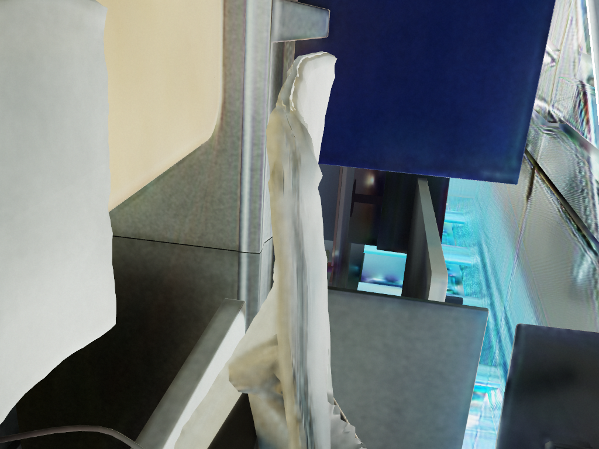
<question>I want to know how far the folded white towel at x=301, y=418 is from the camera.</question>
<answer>0.063 metres.</answer>
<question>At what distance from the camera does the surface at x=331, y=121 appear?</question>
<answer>0.788 metres.</answer>
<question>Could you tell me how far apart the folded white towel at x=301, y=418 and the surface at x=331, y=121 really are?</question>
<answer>0.743 metres.</answer>
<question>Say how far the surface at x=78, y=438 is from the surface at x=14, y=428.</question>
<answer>0.841 metres.</answer>
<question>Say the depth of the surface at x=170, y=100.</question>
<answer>0.600 metres.</answer>
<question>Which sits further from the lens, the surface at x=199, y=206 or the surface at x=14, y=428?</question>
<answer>The surface at x=14, y=428.</answer>
